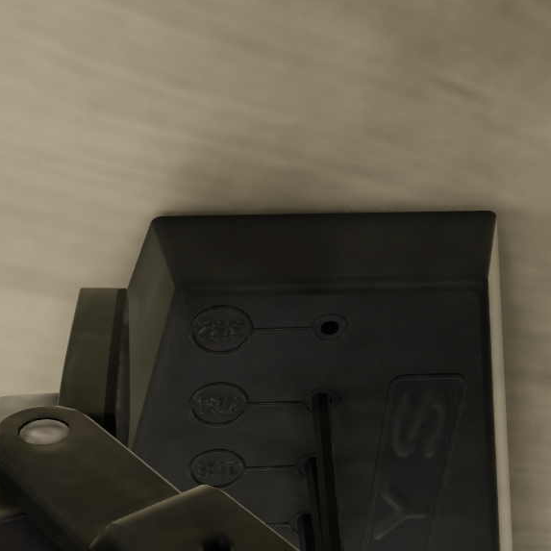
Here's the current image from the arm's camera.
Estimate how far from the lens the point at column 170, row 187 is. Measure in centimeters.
17.7 centimeters
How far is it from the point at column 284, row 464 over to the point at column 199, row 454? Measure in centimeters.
1.6 centimeters
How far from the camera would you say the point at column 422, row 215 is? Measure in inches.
7.3 inches
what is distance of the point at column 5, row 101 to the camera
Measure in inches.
6.4 inches
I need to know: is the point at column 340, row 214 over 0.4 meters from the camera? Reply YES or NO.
NO
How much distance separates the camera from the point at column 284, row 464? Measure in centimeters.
20.1 centimeters
